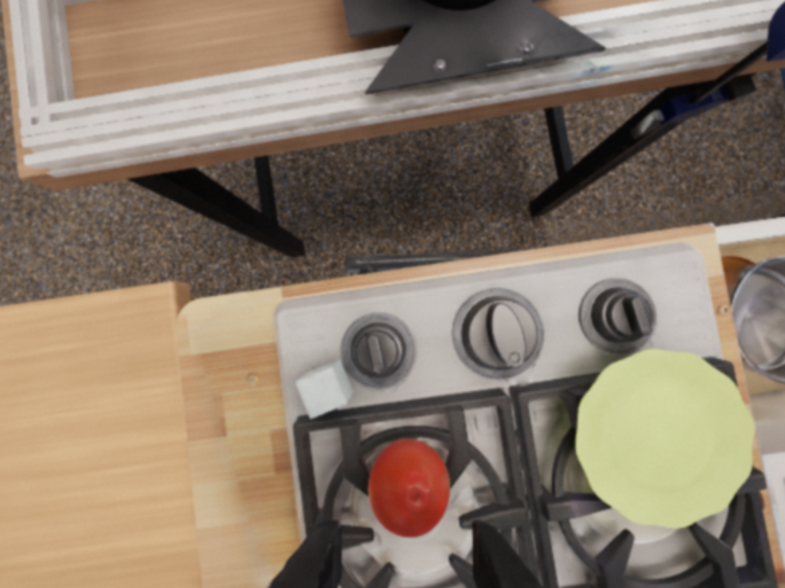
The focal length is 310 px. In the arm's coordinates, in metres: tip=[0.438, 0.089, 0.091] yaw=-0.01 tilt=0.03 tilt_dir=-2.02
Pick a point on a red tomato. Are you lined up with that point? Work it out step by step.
Red tomato: pixel (407, 504)
Spot straight below the gripper: (405, 514)
Error right in the picture ≈ 0.001 m
Error up in the picture ≈ 0.004 m
Picture right, in the arm's axes = (cos(yaw), sin(yaw)) = (cos(-0.01), sin(-0.01)) = (1.000, -0.010)
Picture up, in the arm's axes = (-sin(yaw), cos(yaw)) = (0.010, 1.000)
Move = error right × picture right + error up × picture up = 0.001 × (1.000, -0.010) + 0.004 × (0.010, 1.000) = (0.001, 0.004) m
New position = tip + move = (0.438, 0.089) + (0.001, 0.004) = (0.439, 0.093) m
Distance to move = √(0.001² + 0.004²) = 0.004 m
Lined up (within 0.02 m)? 0.004 < 0.02, so yes
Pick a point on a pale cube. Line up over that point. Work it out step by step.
Pale cube: pixel (326, 382)
Spot straight below the gripper: (405, 514)
Error right in the picture ≈ -0.046 m
Error up in the picture ≈ 0.057 m
Picture right, in the arm's axes = (cos(yaw), sin(yaw)) = (cos(-0.01), sin(-0.01)) = (1.000, -0.010)
Picture up, in the arm's axes = (-sin(yaw), cos(yaw)) = (0.010, 1.000)
Move = error right × picture right + error up × picture up = -0.046 × (1.000, -0.010) + 0.057 × (0.010, 1.000) = (-0.045, 0.057) m
New position = tip + move = (0.438, 0.089) + (-0.045, 0.057) = (0.393, 0.146) m
Distance to move = √((-0.045)² + 0.057²) = 0.073 m
Lined up to begin with (within 0.02 m)? 0.073 ≥ 0.02, so no
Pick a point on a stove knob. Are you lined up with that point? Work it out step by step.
Stove knob: pixel (377, 362)
Spot straight below the gripper: (405, 514)
Error right in the picture ≈ -0.017 m
Error up in the picture ≈ 0.068 m
Picture right, in the arm's axes = (cos(yaw), sin(yaw)) = (cos(-0.01), sin(-0.01)) = (1.000, -0.010)
Picture up, in the arm's axes = (-sin(yaw), cos(yaw)) = (0.010, 1.000)
Move = error right × picture right + error up × picture up = -0.017 × (1.000, -0.010) + 0.068 × (0.010, 1.000) = (-0.016, 0.068) m
New position = tip + move = (0.438, 0.089) + (-0.016, 0.068) = (0.422, 0.157) m
Distance to move = √((-0.016)² + 0.068²) = 0.070 m
Lined up (within 0.02 m)? 0.070 ≥ 0.02, so no
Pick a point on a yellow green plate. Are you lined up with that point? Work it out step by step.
Yellow green plate: pixel (643, 448)
Spot straight below the gripper: (405, 514)
Error right in the picture ≈ 0.134 m
Error up in the picture ≈ 0.021 m
Picture right, in the arm's axes = (cos(yaw), sin(yaw)) = (cos(-0.01), sin(-0.01)) = (1.000, -0.010)
Picture up, in the arm's axes = (-sin(yaw), cos(yaw)) = (0.010, 1.000)
Move = error right × picture right + error up × picture up = 0.134 × (1.000, -0.010) + 0.021 × (0.010, 1.000) = (0.134, 0.020) m
New position = tip + move = (0.438, 0.089) + (0.134, 0.020) = (0.572, 0.109) m
Distance to move = √(0.134² + 0.020²) = 0.135 m
Lined up (within 0.02 m)? 0.135 ≥ 0.02, so no
